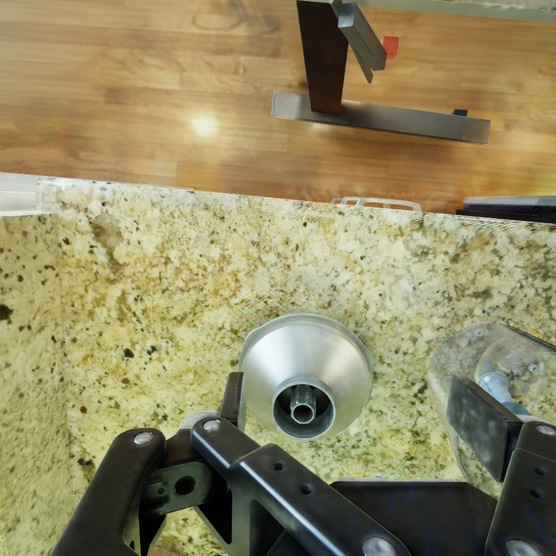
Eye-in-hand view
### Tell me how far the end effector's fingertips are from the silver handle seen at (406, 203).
Measured from the fingertips, the silver handle seen at (406, 203) is 334 millimeters away.

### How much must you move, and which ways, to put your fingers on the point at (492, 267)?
In the tool frame, the point at (492, 267) is offset from the fingertips by 180 millimeters to the right, 25 millimeters up and 190 millimeters forward.

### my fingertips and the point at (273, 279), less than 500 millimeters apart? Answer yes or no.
Yes

